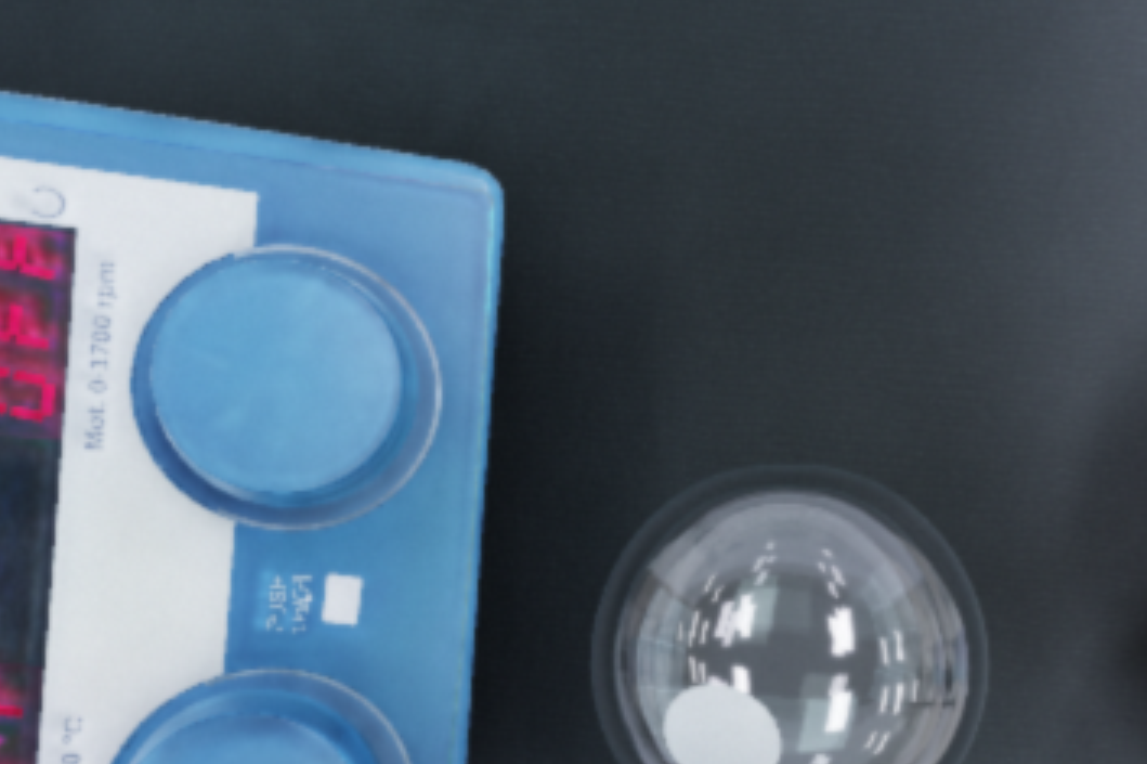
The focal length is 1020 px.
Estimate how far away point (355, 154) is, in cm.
15.5
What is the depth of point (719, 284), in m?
0.19
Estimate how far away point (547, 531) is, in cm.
18.7
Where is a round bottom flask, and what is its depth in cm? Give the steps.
Location: (729, 642)
Edges: (601, 721), (978, 721)
Apparent size = 978 - 601 = 377 px
Physical size ≈ 4.3 cm
Depth = focal length · physical size / apparent size = 1020 · 4.3 / 377 = 11.6 cm
